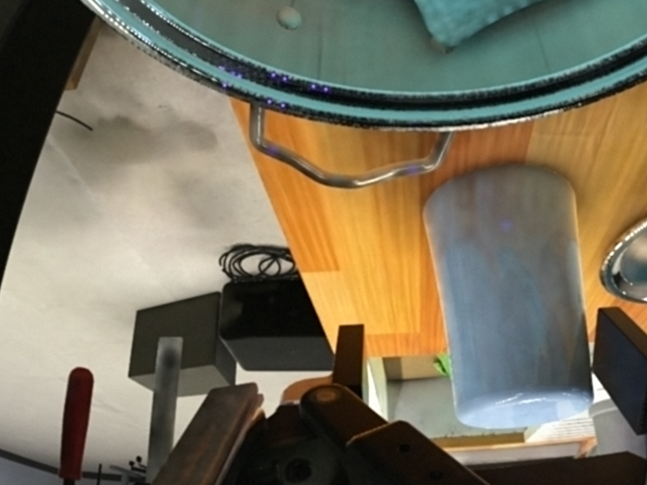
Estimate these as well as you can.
Does the light blue cup at x=501, y=251 fall at a range of less than 30 centimeters from the camera? (Y/N)
Answer: Y
Which is nearer to the camera, would you say: the surface at x=376, y=109 or the surface at x=634, y=354? Tell me briefly.
Answer: It's the surface at x=376, y=109.
What's the depth of the surface at x=89, y=163 in this frame? Tell me briefly.
Answer: The camera is 108.4 centimeters from the surface at x=89, y=163.
What depth would a depth sensor at the camera report for the surface at x=214, y=353? Tell me briefly.
Answer: Approximately 149.0 centimeters.
